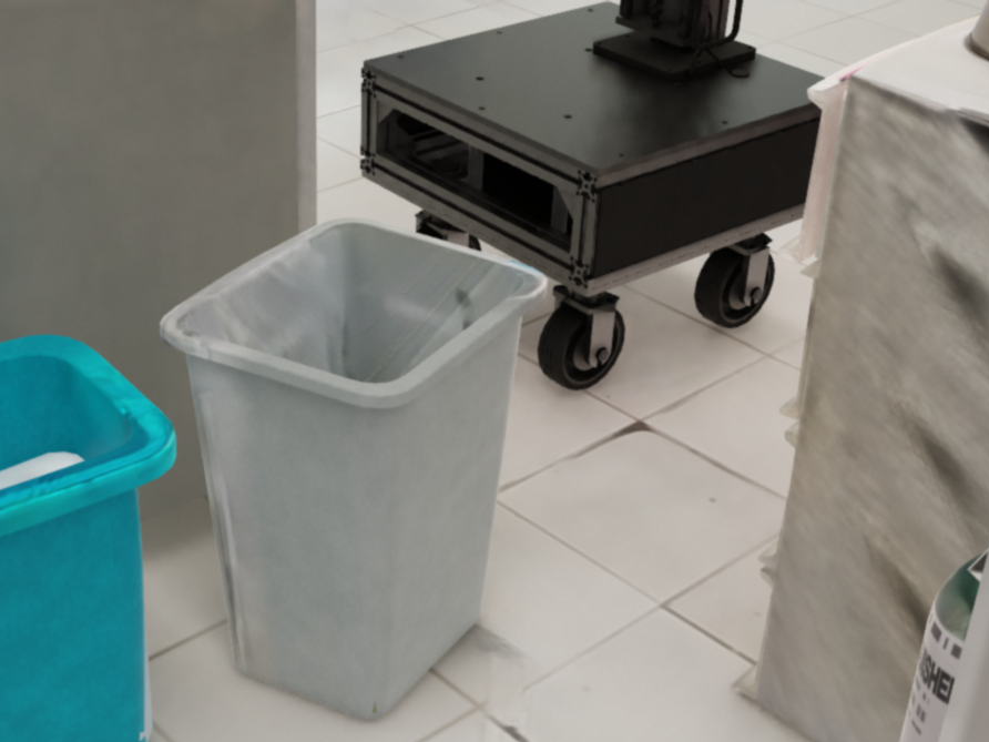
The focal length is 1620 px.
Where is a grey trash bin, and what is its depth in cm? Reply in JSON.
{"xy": [348, 501], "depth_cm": 160.7}
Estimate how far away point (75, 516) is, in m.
1.486
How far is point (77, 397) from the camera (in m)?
1.621
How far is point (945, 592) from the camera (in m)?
1.210
